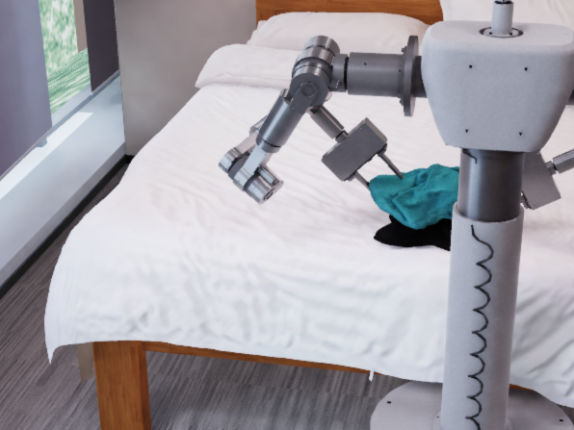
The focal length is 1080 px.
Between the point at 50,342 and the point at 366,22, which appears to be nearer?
the point at 50,342

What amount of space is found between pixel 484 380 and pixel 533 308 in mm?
259

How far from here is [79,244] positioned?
291.1 centimetres

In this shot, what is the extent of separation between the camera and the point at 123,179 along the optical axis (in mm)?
3238

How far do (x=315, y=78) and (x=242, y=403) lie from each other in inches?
52.46

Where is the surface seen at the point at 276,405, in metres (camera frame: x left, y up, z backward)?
(0.031, -0.580, -3.283)

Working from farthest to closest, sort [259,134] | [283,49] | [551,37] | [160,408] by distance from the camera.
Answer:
[283,49] > [160,408] > [259,134] > [551,37]

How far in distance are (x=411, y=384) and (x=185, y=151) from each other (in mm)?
1045

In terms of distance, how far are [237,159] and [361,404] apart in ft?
3.298

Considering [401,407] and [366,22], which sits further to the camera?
[366,22]

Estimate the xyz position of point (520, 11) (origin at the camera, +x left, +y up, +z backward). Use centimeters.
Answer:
(-89.7, 78.4, -415.5)

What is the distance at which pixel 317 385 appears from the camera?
338.1cm

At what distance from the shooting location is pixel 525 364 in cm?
270.8

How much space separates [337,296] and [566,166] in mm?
691

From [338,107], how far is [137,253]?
1.162 meters

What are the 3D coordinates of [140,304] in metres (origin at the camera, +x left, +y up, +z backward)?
(0.389, -0.237, -2.863)

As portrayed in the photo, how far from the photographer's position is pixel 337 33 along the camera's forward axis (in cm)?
423.7

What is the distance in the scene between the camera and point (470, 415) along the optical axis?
257.3 centimetres

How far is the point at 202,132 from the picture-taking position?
138.42 inches

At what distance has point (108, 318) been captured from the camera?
2887mm

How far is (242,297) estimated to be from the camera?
2.821 meters

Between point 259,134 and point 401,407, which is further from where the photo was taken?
point 401,407

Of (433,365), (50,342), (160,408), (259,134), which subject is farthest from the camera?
(160,408)
